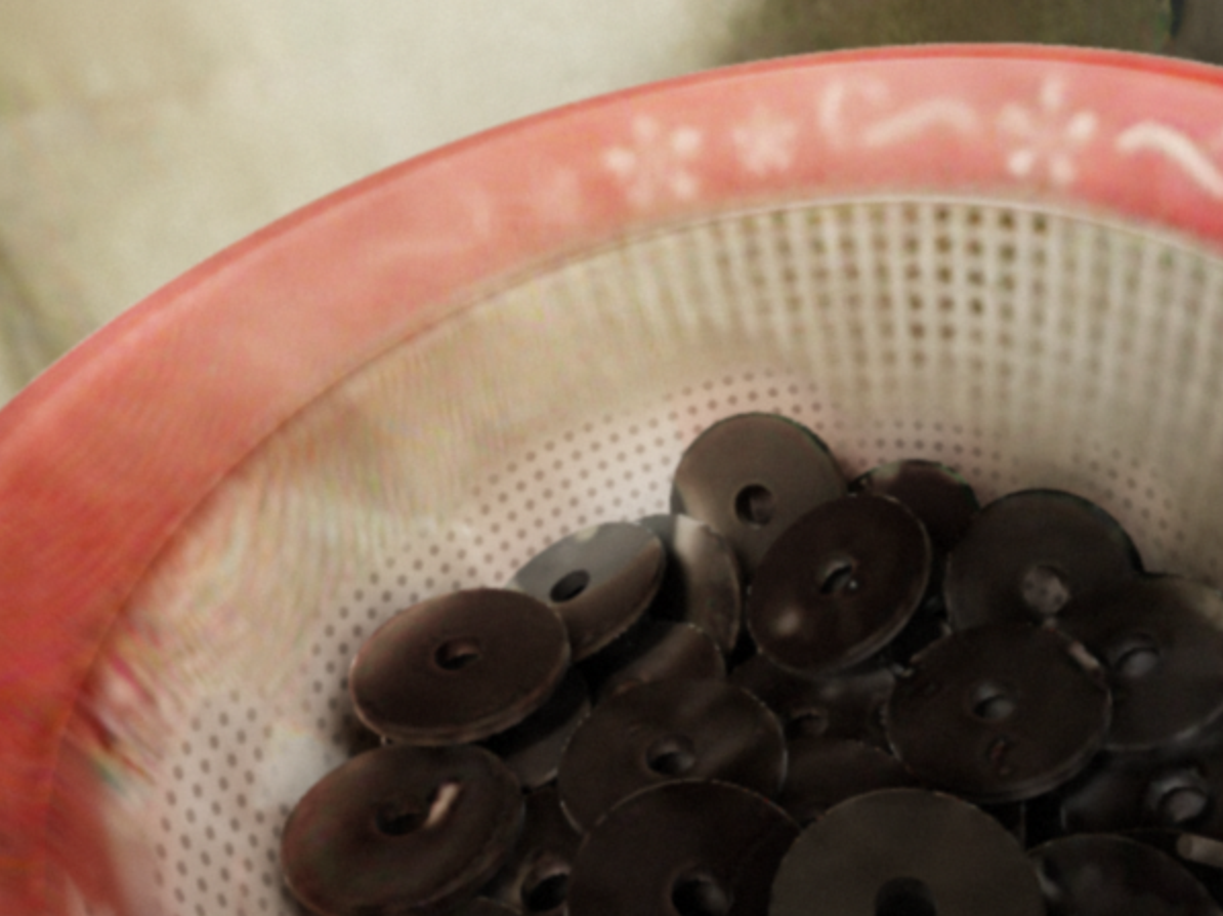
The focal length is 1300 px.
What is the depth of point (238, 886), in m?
0.158
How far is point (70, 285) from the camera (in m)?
0.305
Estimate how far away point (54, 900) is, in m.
0.123
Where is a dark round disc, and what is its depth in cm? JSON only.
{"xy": [451, 642], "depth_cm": 18.9}
